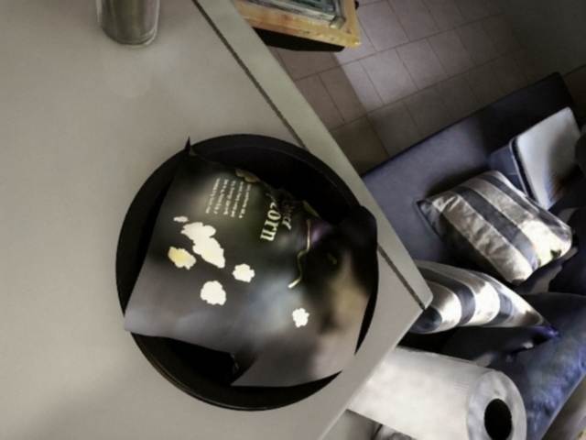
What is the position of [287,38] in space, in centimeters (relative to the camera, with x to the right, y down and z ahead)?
(-1.5, -52.9, 108.1)

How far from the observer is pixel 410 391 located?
1.468 feet

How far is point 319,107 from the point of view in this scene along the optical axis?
6.230ft

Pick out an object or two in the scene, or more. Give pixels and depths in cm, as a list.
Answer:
- black snack bag (280, 322): 21.5 cm
- striped pillow (526, 245): 128.5 cm

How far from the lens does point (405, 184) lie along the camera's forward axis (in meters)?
1.434

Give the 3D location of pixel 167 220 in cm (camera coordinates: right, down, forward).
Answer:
(-7.0, 0.0, 20.6)

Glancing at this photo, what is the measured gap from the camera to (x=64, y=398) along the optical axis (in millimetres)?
225

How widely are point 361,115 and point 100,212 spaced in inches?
74.63

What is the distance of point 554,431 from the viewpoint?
1173 mm

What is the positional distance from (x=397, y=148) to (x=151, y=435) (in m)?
2.006

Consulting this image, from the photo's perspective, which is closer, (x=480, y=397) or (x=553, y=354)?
(x=480, y=397)

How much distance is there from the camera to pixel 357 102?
201.0 cm

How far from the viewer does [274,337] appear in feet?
0.706

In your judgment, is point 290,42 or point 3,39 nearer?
point 3,39

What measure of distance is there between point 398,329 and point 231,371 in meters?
0.169

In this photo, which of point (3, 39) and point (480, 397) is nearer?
point (3, 39)

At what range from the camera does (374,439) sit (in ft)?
1.932

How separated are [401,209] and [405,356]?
967mm
